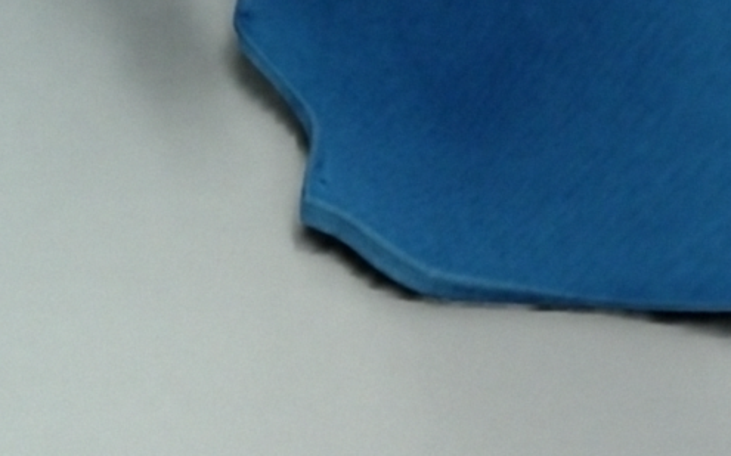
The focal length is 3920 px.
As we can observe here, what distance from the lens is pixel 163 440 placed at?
0.357 m

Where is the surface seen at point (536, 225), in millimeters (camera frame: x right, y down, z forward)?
(16, 0, 377)

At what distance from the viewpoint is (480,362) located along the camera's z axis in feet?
1.205

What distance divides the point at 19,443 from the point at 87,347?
0.016 meters

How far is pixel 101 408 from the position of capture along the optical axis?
0.361 meters

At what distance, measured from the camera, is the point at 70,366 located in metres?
0.367

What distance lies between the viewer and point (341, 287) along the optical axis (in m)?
0.378

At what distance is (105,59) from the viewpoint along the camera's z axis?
41.6 centimetres

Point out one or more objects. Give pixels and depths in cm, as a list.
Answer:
- blue cleaning cloth (458, 42): 39.9 cm

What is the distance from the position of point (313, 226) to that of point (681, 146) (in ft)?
0.122

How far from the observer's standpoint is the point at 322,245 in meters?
0.385

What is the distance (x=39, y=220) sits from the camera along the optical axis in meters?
0.389

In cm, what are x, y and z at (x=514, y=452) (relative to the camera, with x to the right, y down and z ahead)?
(1.4, 2.0, 35.5)
